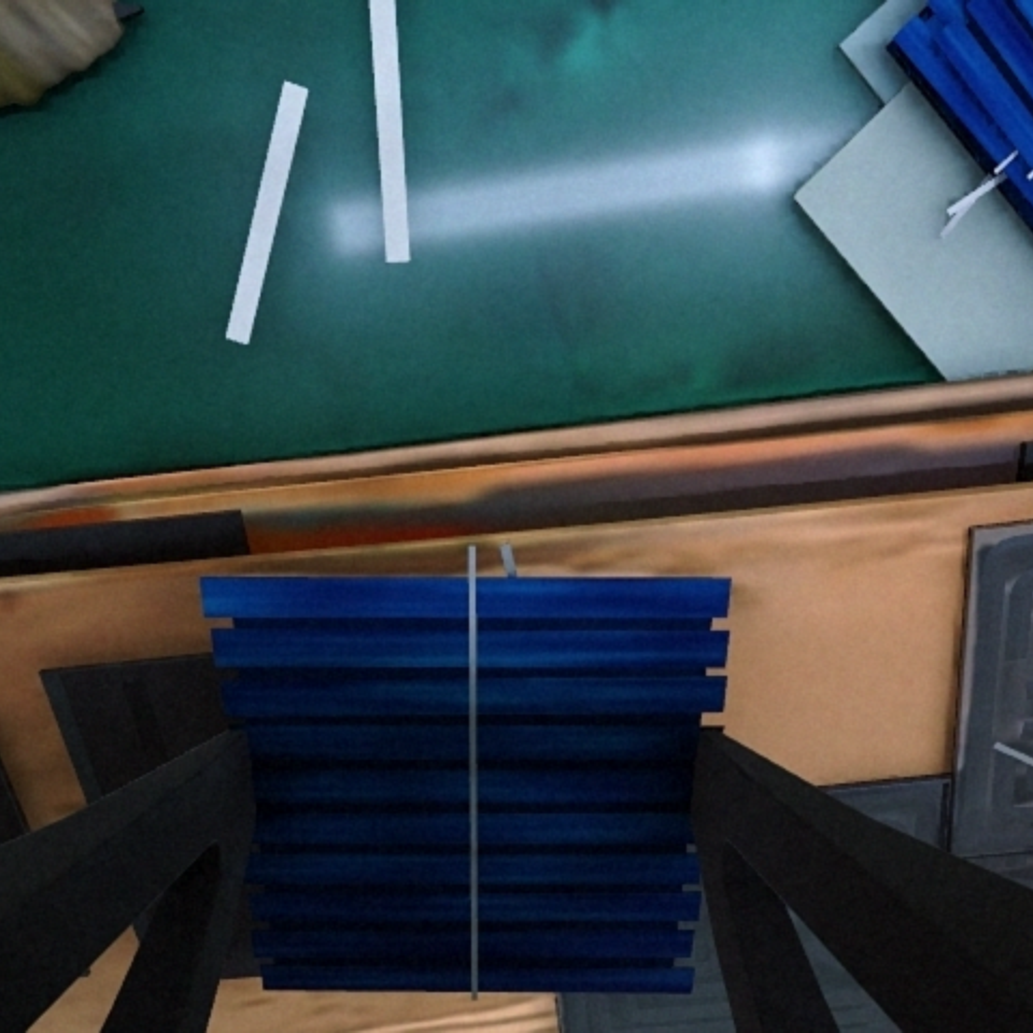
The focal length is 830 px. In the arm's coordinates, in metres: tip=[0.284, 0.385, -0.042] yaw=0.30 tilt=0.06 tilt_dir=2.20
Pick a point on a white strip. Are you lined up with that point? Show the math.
White strip: pixel (381, 87)
Going straight down, the gripper lands at: (480, 637)
Gap right in the picture: about -0.021 m
Gap up in the picture: about 0.099 m
Picture right, in the arm's axes = (cos(yaw), sin(yaw)) = (cos(0.30), sin(0.30)) = (0.955, 0.296)
Picture up, in the arm's axes = (-sin(yaw), cos(yaw)) = (-0.296, 0.955)
Move = gap right * picture right + gap up * picture up = -0.021 * (0.955, 0.296) + 0.099 * (-0.296, 0.955) = (-0.049, 0.088) m
New position = tip + move = (0.284, 0.385) + (-0.049, 0.088) = (0.235, 0.473) m
Length of the move = sqrt((-0.049)^2 + 0.088^2) = 0.101 m
Lined up (within 0.02 m)? 0.101 >= 0.02, so no
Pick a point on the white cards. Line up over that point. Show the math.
White cards: pixel (967, 298)
Going straight down, the gripper lands at: (480, 637)
Gap right in the picture: about 0.103 m
Gap up in the picture: about 0.057 m
Picture right, in the arm's axes = (cos(yaw), sin(yaw)) = (cos(0.30), sin(0.30)) = (0.955, 0.296)
Picture up, in the arm's axes = (-sin(yaw), cos(yaw)) = (-0.296, 0.955)
Move = gap right * picture right + gap up * picture up = 0.103 * (0.955, 0.296) + 0.057 * (-0.296, 0.955) = (0.081, 0.085) m
New position = tip + move = (0.284, 0.385) + (0.081, 0.085) = (0.365, 0.470) m
Length of the move = sqrt(0.081^2 + 0.085^2) = 0.117 m
Lined up before moving (within 0.02 m)? 0.117 >= 0.02, so no
